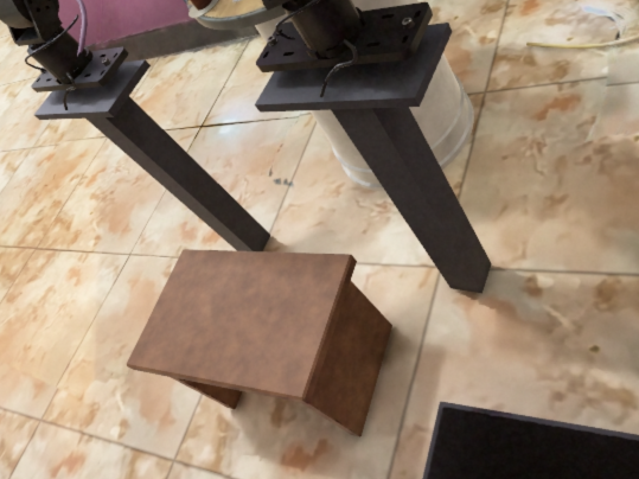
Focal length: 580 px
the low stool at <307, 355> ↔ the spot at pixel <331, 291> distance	9.3 centimetres.
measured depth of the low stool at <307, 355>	74.6 centimetres.
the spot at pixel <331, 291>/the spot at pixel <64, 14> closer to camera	The spot at pixel <331, 291>.
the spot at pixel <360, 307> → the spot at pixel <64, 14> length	170.1 centimetres.
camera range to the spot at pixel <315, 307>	78.2 centimetres.
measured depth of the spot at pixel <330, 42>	57.4 centimetres.
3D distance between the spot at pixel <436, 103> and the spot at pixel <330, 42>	50.1 centimetres.
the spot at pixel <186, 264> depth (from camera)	96.7 centimetres.
